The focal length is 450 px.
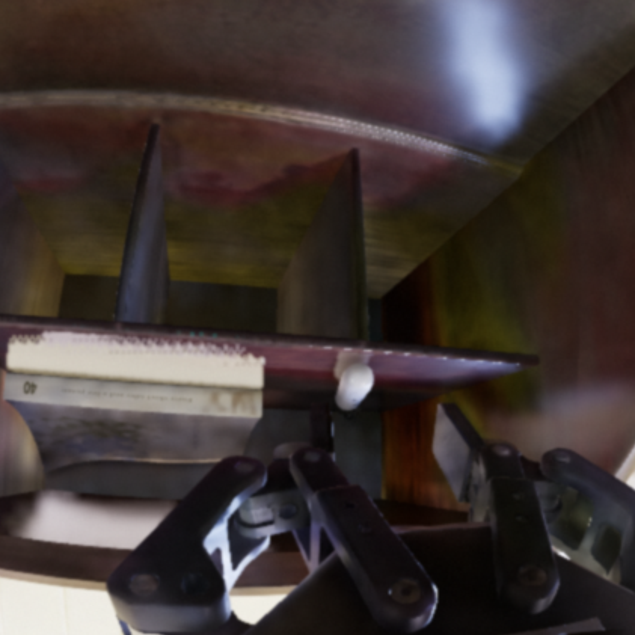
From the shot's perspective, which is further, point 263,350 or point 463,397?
point 463,397

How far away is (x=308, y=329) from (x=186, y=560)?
26.3 cm

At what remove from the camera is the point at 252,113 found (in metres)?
0.24

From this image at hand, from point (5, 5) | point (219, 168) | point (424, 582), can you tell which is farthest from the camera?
point (219, 168)

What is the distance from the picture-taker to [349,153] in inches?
10.65

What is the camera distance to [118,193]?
0.30m

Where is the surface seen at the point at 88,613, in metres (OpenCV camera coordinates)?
(-0.247, 0.312, 0.364)

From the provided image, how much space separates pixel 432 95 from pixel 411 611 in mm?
243

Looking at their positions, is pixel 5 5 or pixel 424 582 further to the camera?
pixel 5 5

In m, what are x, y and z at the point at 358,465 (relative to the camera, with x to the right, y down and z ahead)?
(0.044, 0.158, 0.465)

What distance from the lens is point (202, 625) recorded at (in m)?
0.07

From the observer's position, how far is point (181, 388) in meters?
0.32

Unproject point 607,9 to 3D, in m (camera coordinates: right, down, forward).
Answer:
(0.137, -0.150, 0.149)

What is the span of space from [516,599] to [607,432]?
175mm

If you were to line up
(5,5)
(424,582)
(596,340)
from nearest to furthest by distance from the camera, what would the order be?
(424,582), (5,5), (596,340)

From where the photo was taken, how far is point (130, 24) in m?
0.17

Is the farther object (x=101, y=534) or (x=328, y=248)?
(x=328, y=248)

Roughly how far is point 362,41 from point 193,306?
33.1 cm

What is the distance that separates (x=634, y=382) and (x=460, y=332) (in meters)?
0.17

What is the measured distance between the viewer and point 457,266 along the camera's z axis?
364mm

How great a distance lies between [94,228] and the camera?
13.73 inches

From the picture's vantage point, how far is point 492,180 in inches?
11.48

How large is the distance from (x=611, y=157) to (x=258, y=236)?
275 mm
